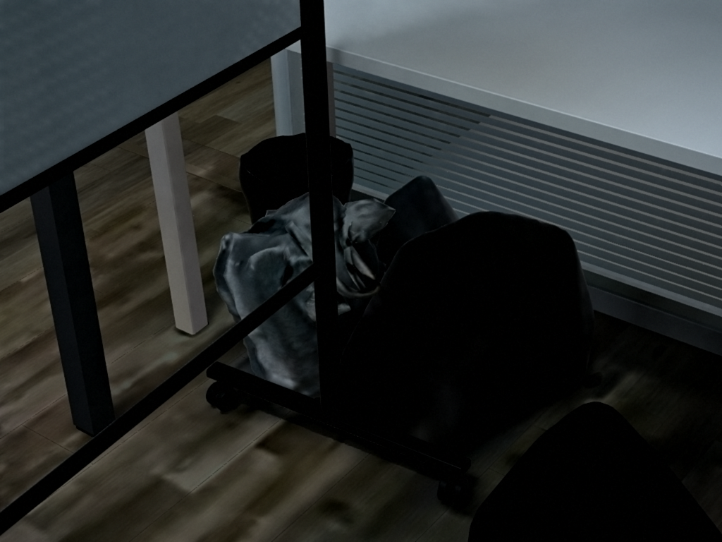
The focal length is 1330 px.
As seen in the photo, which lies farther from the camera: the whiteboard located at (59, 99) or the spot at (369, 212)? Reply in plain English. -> The spot at (369, 212) is the farther one.
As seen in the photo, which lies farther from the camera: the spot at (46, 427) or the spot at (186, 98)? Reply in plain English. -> The spot at (46, 427) is the farther one.
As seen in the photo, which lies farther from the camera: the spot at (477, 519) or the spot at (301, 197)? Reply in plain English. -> The spot at (301, 197) is the farther one.
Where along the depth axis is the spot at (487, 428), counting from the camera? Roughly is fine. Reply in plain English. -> 2.4 m, roughly.
